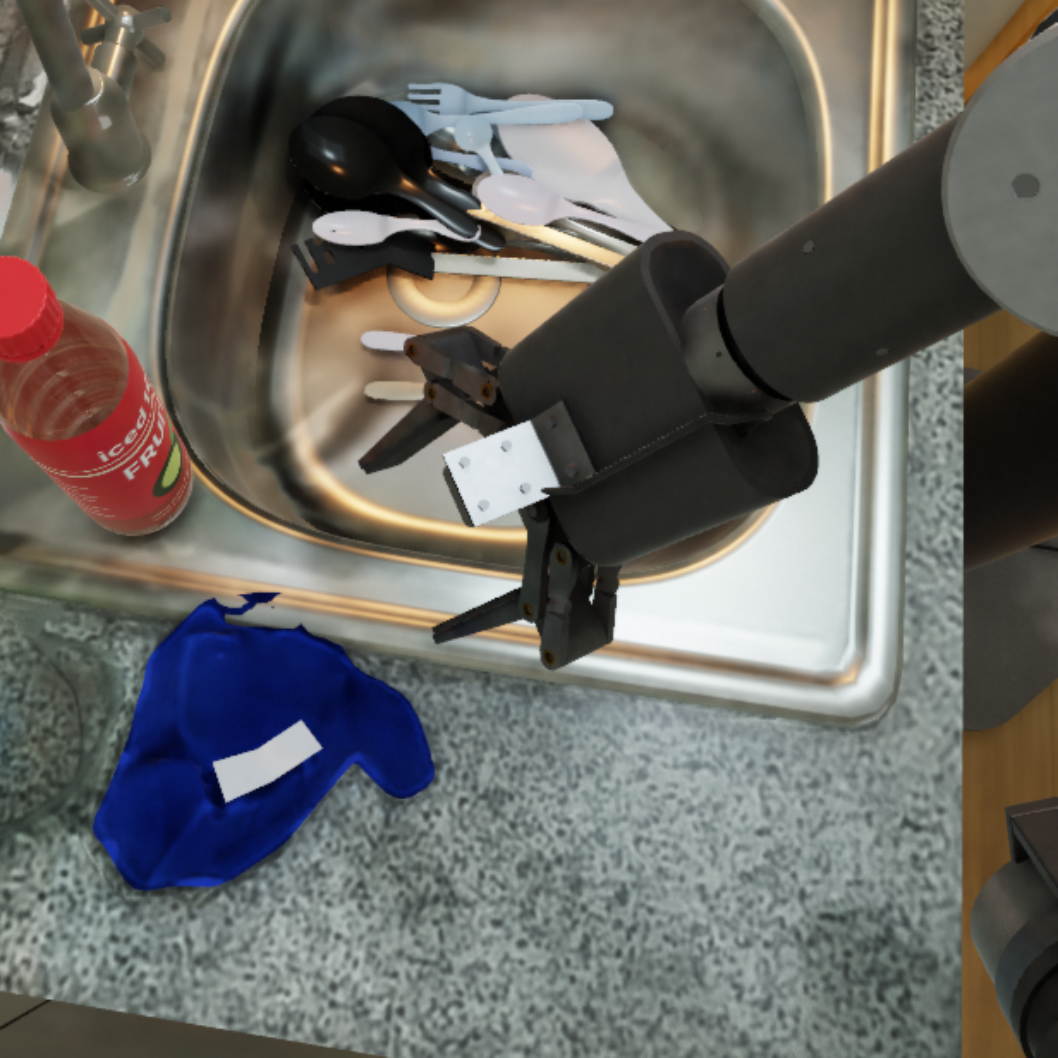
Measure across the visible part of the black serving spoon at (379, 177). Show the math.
Real span ≈ 15.4 cm
Endpoints: (290, 133), (479, 227)
Apparent span = √((479 - 290)² + (227 - 133)²) = 211 px
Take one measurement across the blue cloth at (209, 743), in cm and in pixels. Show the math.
Real span ≈ 13.8 cm
Endpoints: (106, 791), (363, 673)
Apparent span = √((363 - 106)² + (791 - 673)²) = 283 px
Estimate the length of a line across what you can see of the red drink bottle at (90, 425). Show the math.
Real span ≈ 5.8 cm
Endpoints: (36, 462), (151, 384)
Apparent span = √((151 - 36)² + (462 - 384)²) = 139 px
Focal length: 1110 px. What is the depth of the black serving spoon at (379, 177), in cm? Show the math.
Depth = focal length × real span / apparent span = 1110 × 15.4 / 211 = 81.0 cm
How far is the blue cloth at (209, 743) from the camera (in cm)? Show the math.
Depth = focal length × real span / apparent span = 1110 × 13.8 / 283 = 54.1 cm
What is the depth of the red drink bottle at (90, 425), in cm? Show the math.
Depth = focal length × real span / apparent span = 1110 × 5.8 / 139 = 46.3 cm
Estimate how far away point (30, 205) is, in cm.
64.9
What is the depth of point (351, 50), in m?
0.803
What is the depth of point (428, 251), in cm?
82.2
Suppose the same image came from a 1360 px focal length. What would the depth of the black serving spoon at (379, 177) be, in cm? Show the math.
Depth = focal length × real span / apparent span = 1360 × 15.4 / 211 = 99.3 cm
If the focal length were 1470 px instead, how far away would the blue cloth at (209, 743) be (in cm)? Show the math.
Depth = focal length × real span / apparent span = 1470 × 13.8 / 283 = 71.7 cm
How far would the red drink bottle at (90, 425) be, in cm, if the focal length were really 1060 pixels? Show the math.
Depth = focal length × real span / apparent span = 1060 × 5.8 / 139 = 44.2 cm
